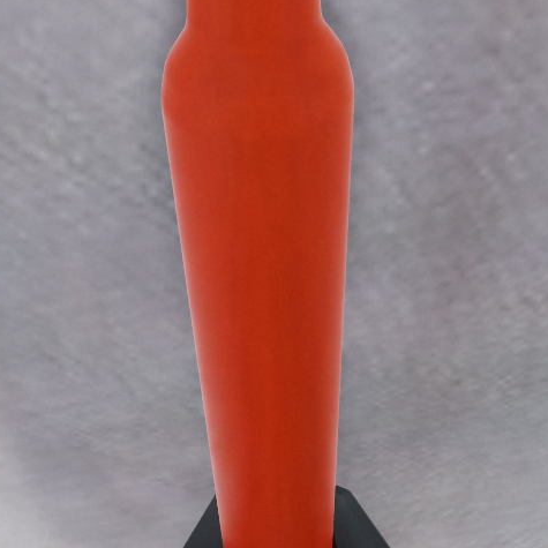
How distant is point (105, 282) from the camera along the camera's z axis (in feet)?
0.27

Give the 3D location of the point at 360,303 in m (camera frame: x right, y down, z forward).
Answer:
(0.011, 0.004, 0.085)

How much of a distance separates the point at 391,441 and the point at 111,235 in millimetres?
54

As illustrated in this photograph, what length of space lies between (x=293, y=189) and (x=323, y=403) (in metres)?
0.02

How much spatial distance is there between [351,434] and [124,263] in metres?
0.04

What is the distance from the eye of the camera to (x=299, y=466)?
58 mm

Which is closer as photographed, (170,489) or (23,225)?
(23,225)

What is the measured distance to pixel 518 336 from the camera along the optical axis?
9.0 cm

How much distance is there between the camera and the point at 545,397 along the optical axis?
0.10m

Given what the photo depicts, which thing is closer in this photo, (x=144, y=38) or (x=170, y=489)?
(x=144, y=38)

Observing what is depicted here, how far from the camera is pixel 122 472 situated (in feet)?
0.35

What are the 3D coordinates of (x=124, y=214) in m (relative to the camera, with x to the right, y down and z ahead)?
(-0.016, -0.007, 0.075)

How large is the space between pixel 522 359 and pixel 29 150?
0.07m

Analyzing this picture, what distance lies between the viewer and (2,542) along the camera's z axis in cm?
12.0

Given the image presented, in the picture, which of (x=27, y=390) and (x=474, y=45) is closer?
(x=474, y=45)

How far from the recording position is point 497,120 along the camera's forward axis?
0.07 metres

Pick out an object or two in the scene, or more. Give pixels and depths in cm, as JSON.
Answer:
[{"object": "red candle", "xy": [280, 202], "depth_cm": 4.0}]

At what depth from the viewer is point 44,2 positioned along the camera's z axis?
2.33 inches
